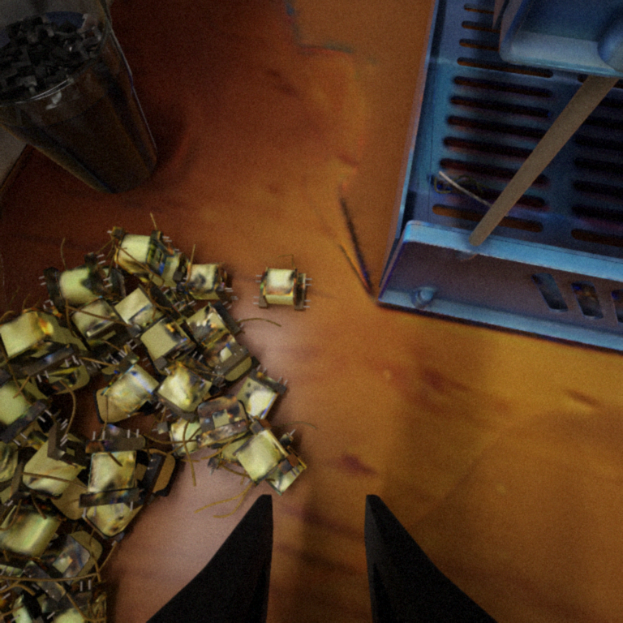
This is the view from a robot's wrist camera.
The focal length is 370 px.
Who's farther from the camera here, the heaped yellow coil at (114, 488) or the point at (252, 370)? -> Between the heaped yellow coil at (114, 488) and the point at (252, 370), the object deeper in the scene is the point at (252, 370).
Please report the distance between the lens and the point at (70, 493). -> The point at (70, 493) is at a depth of 5.3 inches.
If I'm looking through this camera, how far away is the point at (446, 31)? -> The estimated depth of the point at (446, 31) from the camera is 8.1 inches.
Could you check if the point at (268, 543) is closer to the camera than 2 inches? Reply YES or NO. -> NO
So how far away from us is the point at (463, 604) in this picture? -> The distance from the camera to the point at (463, 604) is 2.2 inches.
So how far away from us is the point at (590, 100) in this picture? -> From the lens, the point at (590, 100) is about 2.4 inches away.
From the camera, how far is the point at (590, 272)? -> The point at (590, 272) has a depth from the camera of 4.2 inches.
